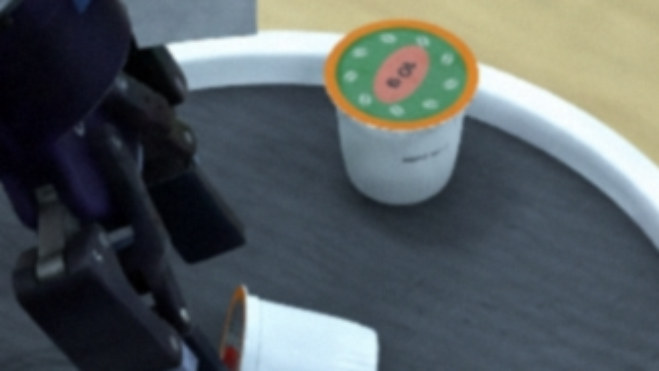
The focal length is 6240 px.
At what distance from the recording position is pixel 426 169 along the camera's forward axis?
6.659ft

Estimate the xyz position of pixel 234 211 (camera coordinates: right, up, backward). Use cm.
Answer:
(-3.1, -0.9, -204.1)

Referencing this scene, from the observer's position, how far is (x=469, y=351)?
1999 millimetres

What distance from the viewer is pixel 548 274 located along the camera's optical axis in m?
2.022

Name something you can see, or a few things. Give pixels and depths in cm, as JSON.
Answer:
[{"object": "upright coffee pod", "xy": [428, 86], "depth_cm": 201.9}]

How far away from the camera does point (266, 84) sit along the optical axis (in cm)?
208.1

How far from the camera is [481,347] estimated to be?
2000 mm

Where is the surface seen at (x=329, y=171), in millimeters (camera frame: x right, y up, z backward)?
(0, 5, -2054)

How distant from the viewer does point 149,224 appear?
1.877 metres

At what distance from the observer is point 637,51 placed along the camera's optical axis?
7.718ft

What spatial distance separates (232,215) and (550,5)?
0.428 m

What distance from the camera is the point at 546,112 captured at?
2.058 metres
